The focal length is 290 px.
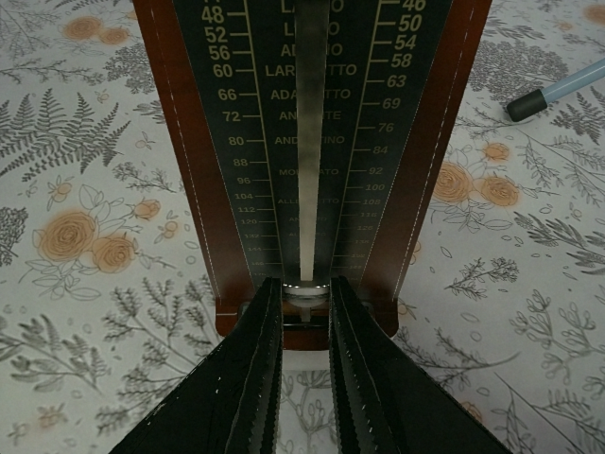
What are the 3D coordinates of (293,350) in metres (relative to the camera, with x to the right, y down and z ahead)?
(-0.004, 0.052, 0.123)

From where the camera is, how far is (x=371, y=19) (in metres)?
0.04

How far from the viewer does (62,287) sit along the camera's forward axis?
0.653 ft

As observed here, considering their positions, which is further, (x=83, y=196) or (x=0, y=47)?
(x=0, y=47)

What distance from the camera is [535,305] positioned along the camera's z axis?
193 mm

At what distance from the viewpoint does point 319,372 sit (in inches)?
6.96

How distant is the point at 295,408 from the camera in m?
0.17

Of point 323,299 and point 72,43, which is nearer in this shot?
point 323,299

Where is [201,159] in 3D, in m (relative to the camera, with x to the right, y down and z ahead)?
(-0.020, -0.013, 0.057)

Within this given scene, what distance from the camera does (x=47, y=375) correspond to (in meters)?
0.18

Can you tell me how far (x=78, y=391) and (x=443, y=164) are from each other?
297 millimetres

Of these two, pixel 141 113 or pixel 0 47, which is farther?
pixel 0 47

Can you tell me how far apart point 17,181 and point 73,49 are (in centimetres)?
16.1

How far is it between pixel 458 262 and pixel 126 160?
0.27 meters

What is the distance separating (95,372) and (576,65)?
0.48m

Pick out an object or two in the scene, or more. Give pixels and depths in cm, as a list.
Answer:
- light blue music stand (522, 110): 24.2 cm

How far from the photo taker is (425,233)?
21.4 cm

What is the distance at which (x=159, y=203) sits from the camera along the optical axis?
0.23 meters
